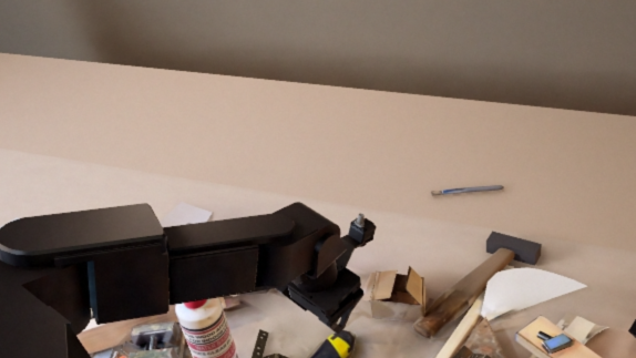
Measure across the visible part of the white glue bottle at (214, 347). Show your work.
Actual size: about 6.1 cm
Endpoints: (191, 355), (233, 341)
Size in pixels = sqrt((233 - 191)^2 + (355 - 341)^2) = 44 px
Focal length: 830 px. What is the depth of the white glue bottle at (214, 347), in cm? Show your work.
Depth = focal length * actual size / size in pixels = 830 * 6.1 / 44 = 115.1 cm
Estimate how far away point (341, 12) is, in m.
2.232
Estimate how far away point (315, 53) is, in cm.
236.7
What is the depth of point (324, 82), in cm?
242.4
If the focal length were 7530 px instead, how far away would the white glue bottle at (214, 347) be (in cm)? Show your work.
Depth = focal length * actual size / size in pixels = 7530 * 6.1 / 44 = 1043.9 cm
